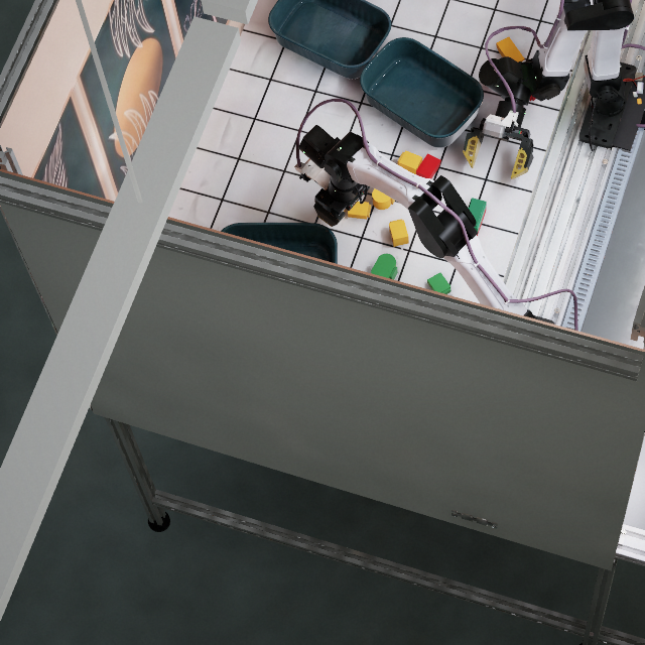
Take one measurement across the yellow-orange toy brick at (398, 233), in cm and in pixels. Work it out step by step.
Physical size ≈ 5.0 cm
Opposite edges: (395, 220), (401, 244)
Apparent size = √((401 - 395)² + (244 - 220)²) = 25 px
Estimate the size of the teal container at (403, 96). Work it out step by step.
Physical size ≈ 24.7 cm
Opposite edges: (372, 58), (470, 123)
Apparent size = √((470 - 372)² + (123 - 58)²) = 118 px
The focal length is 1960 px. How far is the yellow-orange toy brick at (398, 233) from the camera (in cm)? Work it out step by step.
Depth = focal length × physical size / apparent size = 1960 × 5.0 / 25 = 392.0 cm
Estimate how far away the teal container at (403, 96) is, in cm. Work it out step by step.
Depth = focal length × physical size / apparent size = 1960 × 24.7 / 118 = 410.3 cm
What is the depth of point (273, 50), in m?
4.141
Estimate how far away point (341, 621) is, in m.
4.415
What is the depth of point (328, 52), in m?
4.121
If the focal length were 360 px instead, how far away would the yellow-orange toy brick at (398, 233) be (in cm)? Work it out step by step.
Depth = focal length × physical size / apparent size = 360 × 5.0 / 25 = 72.0 cm
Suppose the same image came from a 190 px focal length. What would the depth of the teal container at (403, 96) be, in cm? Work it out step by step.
Depth = focal length × physical size / apparent size = 190 × 24.7 / 118 = 39.8 cm
